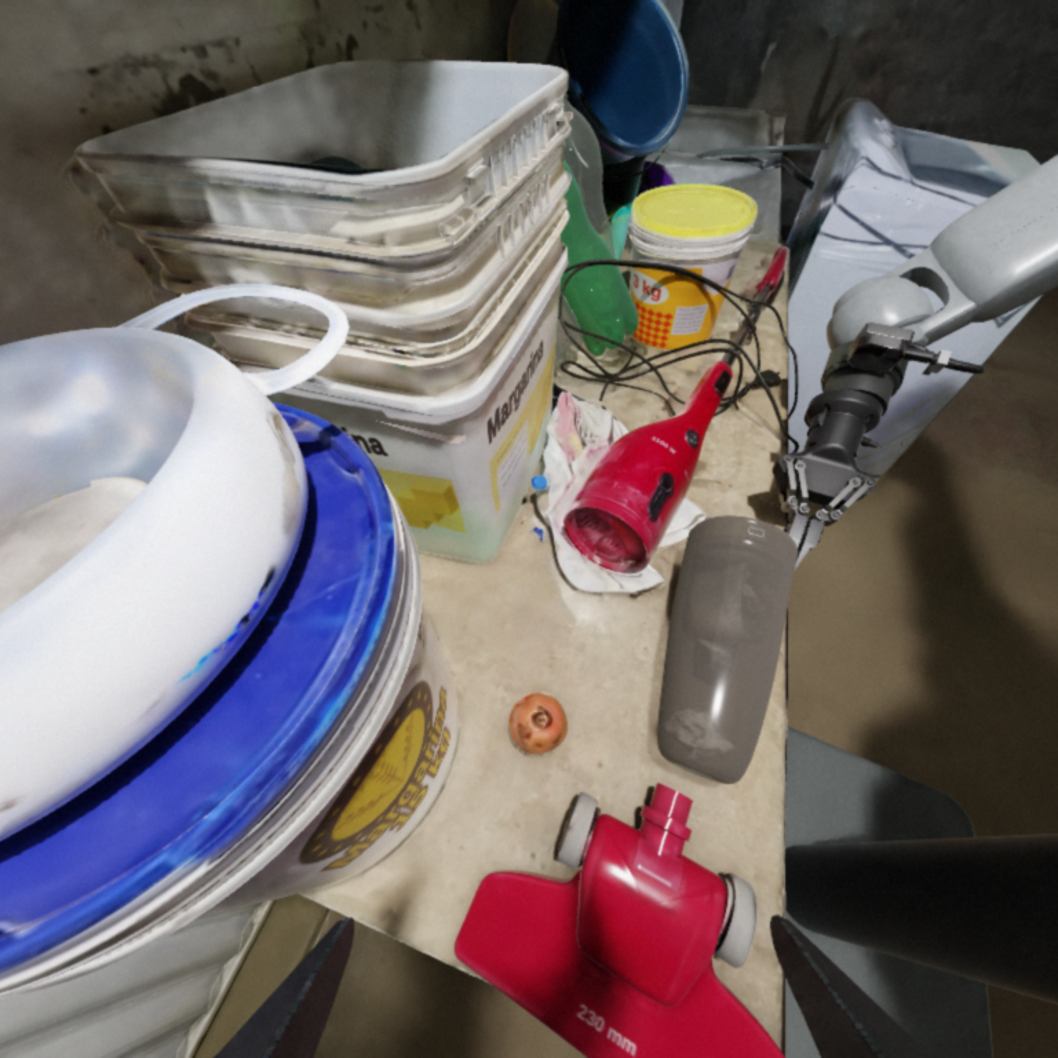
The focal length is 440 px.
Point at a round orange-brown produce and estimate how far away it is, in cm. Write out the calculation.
Location: (542, 734)
Edges: (511, 732), (566, 713)
Span in pixels = √((566 − 511)² + (732 − 713)²) = 58 px
Actual span ≈ 5.1 cm
Depth = focal length × actual span / span in pixels = 440 × 5.1 / 58 = 38.7 cm
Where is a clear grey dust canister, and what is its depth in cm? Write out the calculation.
Location: (747, 634)
Edges: (699, 775), (746, 517)
Span in pixels = √((746 − 699)² + (775 − 517)²) = 262 px
Actual span ≈ 22.7 cm
Depth = focal length × actual span / span in pixels = 440 × 22.7 / 262 = 38.1 cm
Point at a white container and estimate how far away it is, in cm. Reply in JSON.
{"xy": [226, 469], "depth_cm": 15.8}
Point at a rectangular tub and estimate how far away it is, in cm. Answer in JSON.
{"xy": [471, 149], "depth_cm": 24.7}
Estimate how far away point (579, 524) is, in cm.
49.9
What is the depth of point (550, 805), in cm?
38.2
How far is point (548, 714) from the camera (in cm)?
39.0
